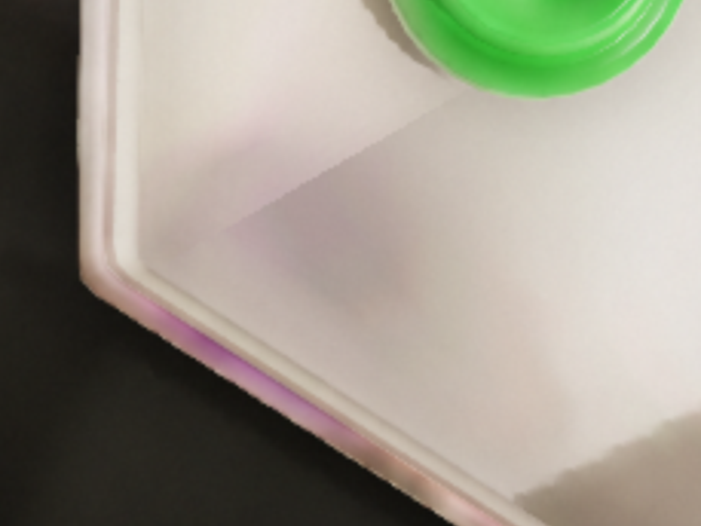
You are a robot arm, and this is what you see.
Tell me the distance from the viewpoint to the spot at pixel x=313, y=331. Give it in centimetres. No need to be exact. Digits only.
23
Next, the distance between the spot at pixel x=414, y=1 and the spot at pixel x=105, y=71. Give it in centimetres. No need to be exact. Digits only.
5
If I'm looking through this camera, how far away is the spot at pixel x=105, y=71 in centimetres? No need to be exact. Digits only.
19
what is distance of the spot at pixel x=414, y=1 to the camera
Give it in centimetres. No need to be exact. Digits only.
22
